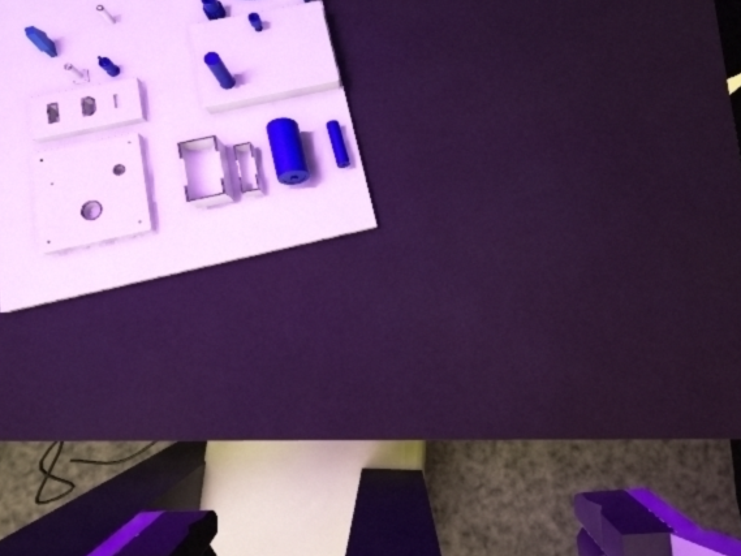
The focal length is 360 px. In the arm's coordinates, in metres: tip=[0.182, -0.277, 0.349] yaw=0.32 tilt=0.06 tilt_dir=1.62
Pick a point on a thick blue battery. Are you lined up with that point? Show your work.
Thick blue battery: at (289, 159)
Where the gripper would land: (391, 369)
Error right in the image: about -0.095 m
Error up in the image: about 0.210 m
Image right, in the arm's axes = (cos(yaw), sin(yaw)) = (cos(0.32), sin(0.32)) = (0.949, 0.315)
Image up, in the arm's axes = (-sin(yaw), cos(yaw)) = (-0.315, 0.949)
Move = error right * image right + error up * image up = -0.095 * (0.949, 0.315) + 0.210 * (-0.315, 0.949) = (-0.156, 0.169) m
New position = tip + move = (0.182, -0.277) + (-0.156, 0.169) = (0.026, -0.108) m
Length of the move = sqrt((-0.156)^2 + 0.169^2) = 0.230 m
Lined up (within 0.02 m)? 0.230 >= 0.02, so no
